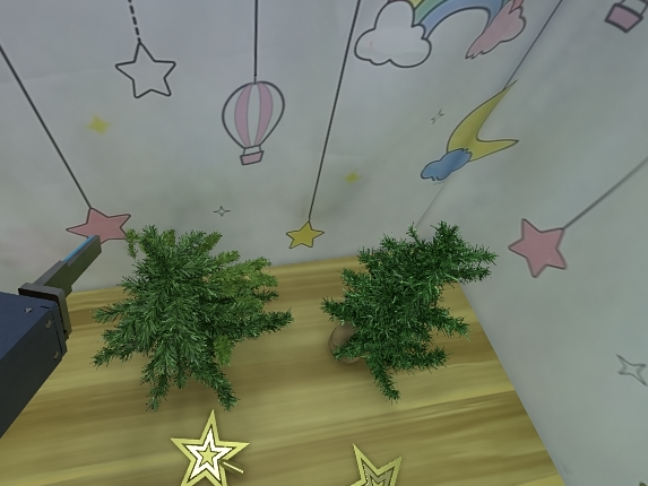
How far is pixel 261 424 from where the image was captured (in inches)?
24.83

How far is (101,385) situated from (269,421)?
33.2 cm

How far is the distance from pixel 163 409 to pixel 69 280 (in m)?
0.489

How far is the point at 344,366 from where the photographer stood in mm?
735

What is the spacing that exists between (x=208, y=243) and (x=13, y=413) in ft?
1.404

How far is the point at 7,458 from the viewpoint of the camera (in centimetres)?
48.9

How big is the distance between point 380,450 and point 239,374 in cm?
29.4

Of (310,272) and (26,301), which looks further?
(310,272)

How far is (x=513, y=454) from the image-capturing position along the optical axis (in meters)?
0.720

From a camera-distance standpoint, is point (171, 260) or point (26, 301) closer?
point (26, 301)

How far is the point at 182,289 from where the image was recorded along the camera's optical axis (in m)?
0.432

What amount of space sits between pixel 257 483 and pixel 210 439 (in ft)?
0.352

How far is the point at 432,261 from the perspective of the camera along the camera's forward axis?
46.4cm

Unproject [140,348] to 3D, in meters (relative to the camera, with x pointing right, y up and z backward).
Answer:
(-0.267, -0.154, -0.448)

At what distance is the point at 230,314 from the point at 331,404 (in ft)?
1.089

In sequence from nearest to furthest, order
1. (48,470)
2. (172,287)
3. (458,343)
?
1. (172,287)
2. (48,470)
3. (458,343)

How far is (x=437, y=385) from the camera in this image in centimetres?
76.1

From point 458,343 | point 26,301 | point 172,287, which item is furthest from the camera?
point 458,343

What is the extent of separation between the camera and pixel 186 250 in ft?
1.530

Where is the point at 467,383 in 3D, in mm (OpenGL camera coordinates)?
(275, -295, -780)

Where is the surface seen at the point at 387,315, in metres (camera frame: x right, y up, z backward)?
(0.082, -0.113, -0.547)

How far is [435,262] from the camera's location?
46.6 cm
